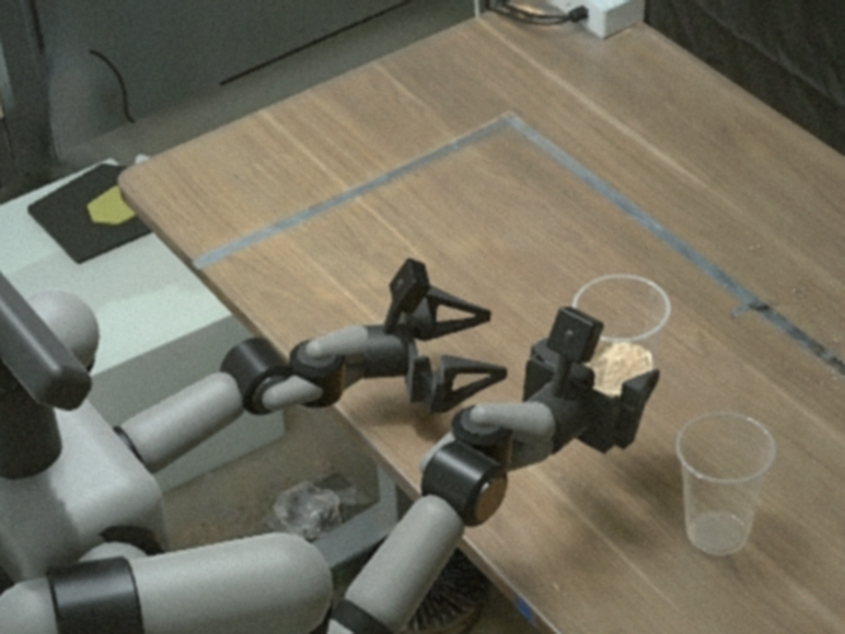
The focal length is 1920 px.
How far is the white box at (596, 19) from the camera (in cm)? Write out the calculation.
Actual size: about 17.4 cm
Edges: (514, 19), (643, 19)
Size in the image = 643 - 514 = 129 px
Depth = focal length * actual size / size in the image = 1920 * 17.4 / 129 = 259.0 cm
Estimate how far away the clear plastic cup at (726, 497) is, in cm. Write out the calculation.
Actual size: about 14.1 cm
Edges: (726, 412), (726, 553)
Size in the image = 553 - 412 = 141 px
Depth = focal length * actual size / size in the image = 1920 * 14.1 / 141 = 192.0 cm
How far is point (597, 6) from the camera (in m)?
2.535
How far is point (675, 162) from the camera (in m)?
2.358
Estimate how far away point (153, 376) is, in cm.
302.4
